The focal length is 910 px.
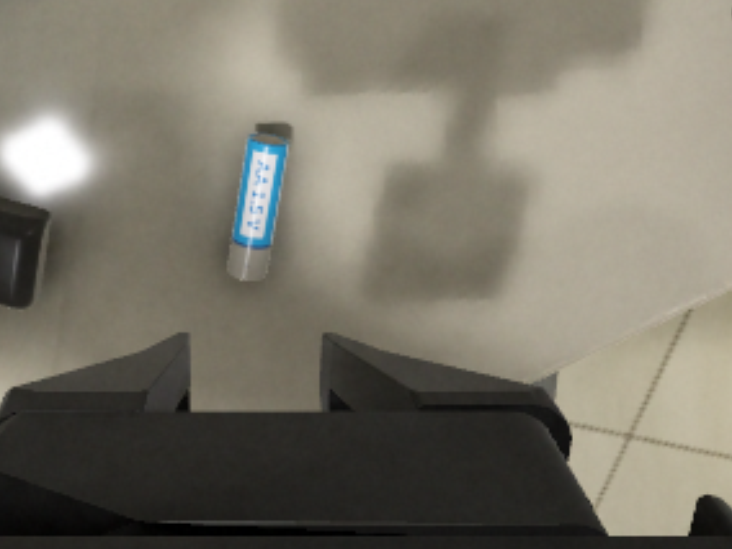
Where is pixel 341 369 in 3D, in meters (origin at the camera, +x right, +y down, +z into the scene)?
(-0.005, 0.017, 0.167)

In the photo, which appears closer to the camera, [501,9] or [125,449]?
[125,449]

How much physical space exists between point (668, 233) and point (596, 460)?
1.113 meters

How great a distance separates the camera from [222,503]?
0.102 metres

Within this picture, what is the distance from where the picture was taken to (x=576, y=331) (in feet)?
1.148

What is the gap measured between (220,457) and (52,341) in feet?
0.785

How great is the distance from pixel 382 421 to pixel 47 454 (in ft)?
0.134

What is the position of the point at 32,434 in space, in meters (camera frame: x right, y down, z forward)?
(-0.040, 0.019, 0.105)

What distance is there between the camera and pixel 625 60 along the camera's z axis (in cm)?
31.1

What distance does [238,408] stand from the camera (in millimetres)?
346

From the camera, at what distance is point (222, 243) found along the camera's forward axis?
1.042ft

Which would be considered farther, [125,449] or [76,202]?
[76,202]

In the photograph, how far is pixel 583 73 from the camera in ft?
1.019

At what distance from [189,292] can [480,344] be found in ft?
0.359

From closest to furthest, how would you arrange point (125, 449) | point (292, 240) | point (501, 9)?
point (125, 449)
point (501, 9)
point (292, 240)

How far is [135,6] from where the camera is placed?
0.281 m

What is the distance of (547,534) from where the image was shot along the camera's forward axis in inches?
3.87
